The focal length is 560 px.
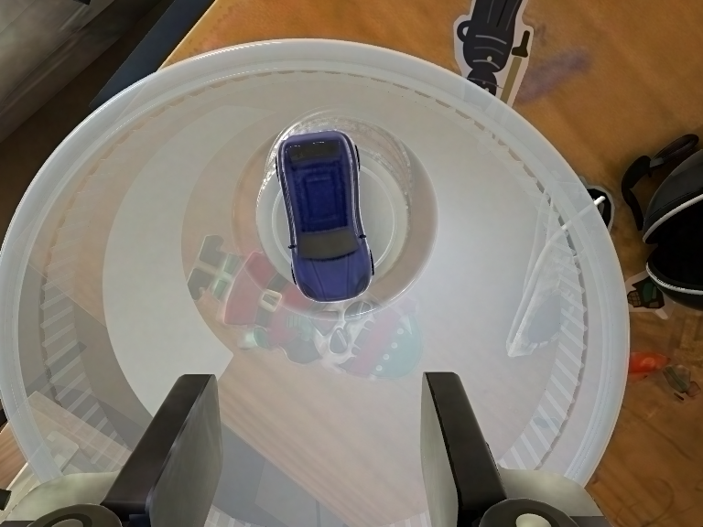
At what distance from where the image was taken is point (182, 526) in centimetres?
8.5

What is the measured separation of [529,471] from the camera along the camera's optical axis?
0.080 meters

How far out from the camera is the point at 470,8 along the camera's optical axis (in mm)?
325

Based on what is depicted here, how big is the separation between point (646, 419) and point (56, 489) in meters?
0.419

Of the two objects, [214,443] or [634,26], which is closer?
[214,443]

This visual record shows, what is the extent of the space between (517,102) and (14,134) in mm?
1276

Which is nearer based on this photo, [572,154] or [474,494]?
[474,494]

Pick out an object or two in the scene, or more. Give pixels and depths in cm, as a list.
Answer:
- black oval case (685,266): 35.8 cm
- small blue toy car (322,276): 21.9 cm

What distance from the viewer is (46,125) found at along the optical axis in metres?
1.252

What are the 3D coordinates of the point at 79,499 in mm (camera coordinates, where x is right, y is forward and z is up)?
(-37, 75, -32)

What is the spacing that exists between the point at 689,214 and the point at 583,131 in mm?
90

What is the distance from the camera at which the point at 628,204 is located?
13.42 inches

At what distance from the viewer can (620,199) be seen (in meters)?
0.356

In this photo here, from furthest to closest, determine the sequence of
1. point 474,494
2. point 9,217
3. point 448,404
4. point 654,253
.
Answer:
point 9,217 > point 654,253 > point 448,404 > point 474,494

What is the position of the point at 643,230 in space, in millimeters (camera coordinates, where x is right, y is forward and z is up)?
(180, 342, 21)

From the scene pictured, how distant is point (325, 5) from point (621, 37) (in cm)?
17.6

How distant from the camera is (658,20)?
32.6 cm

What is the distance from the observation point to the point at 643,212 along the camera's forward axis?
358 millimetres
